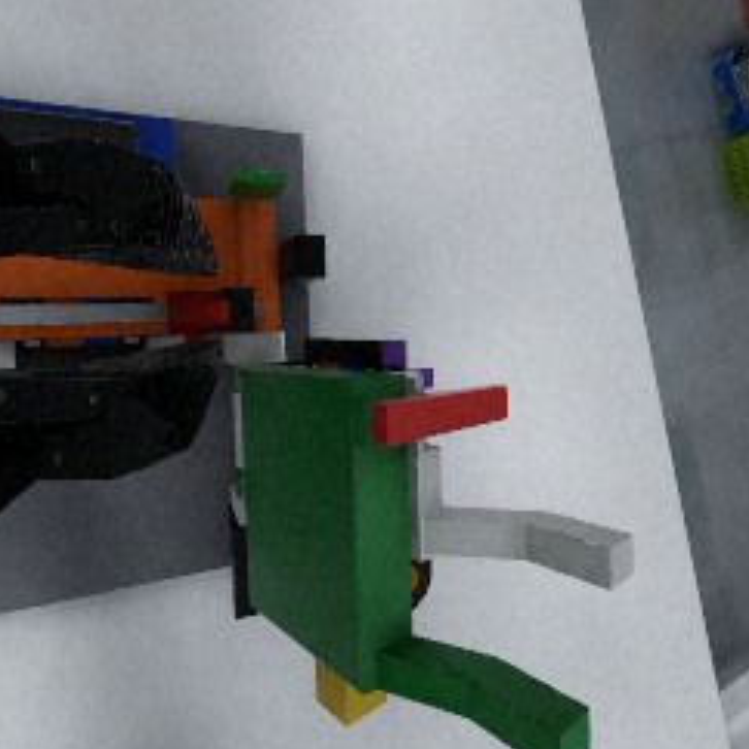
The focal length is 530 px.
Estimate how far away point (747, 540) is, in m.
1.69
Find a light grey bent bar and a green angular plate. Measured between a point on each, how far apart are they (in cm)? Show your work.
Light grey bent bar: at (471, 533), depth ≈ 16.9 cm
Green angular plate: at (326, 592), depth ≈ 17.2 cm
Difference in the image plane ≈ 5.1 cm
Depth difference = 17.2 - 16.9 = 0.3 cm
Straight-line distance = √(difference in the image plane² + depth difference²) = √(5.1² + 0.3²) = 5.1 cm
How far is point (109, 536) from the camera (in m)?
0.25
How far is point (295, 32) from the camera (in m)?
0.29
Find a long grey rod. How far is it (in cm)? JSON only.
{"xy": [85, 311], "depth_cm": 19.7}
